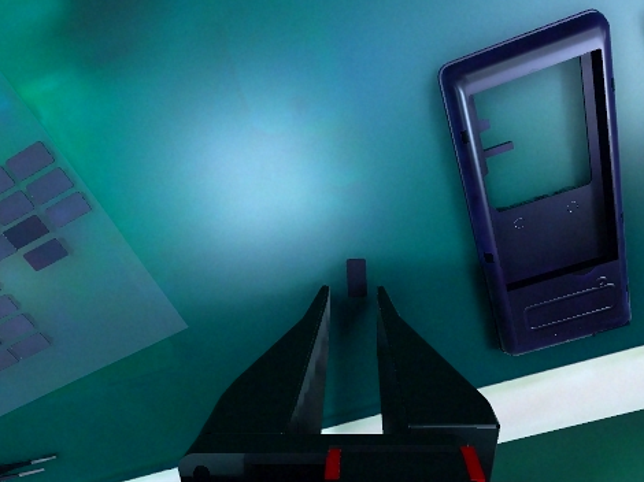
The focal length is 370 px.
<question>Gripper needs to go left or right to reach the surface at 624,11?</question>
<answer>right</answer>
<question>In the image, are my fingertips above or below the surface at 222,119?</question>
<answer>below</answer>
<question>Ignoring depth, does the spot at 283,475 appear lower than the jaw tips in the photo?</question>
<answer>yes</answer>
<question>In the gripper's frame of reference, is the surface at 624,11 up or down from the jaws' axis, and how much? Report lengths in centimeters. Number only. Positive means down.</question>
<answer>-11.2</answer>
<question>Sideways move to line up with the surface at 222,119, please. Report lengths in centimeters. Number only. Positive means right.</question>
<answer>-4.9</answer>
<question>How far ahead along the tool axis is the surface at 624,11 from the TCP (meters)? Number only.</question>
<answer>0.008</answer>
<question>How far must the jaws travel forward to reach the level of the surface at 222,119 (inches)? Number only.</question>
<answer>0.3</answer>
